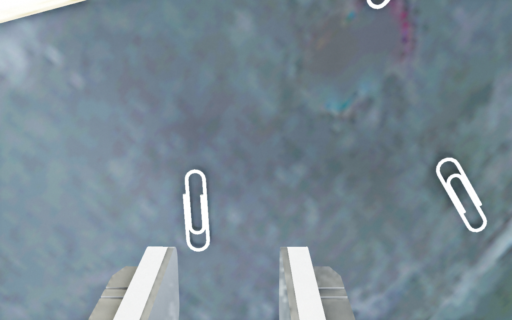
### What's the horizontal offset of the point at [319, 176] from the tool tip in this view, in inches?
1.1 inches to the right

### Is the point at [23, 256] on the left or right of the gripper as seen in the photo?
left

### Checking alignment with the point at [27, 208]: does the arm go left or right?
left

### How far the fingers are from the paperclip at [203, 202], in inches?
approximately 2.0 inches

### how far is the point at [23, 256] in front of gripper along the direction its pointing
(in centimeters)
approximately 5.2 centimeters

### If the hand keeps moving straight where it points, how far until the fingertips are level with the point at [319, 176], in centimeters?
approximately 5.3 centimeters

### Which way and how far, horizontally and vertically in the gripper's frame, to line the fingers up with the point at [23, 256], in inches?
2.8 inches to the left, 0.6 inches down

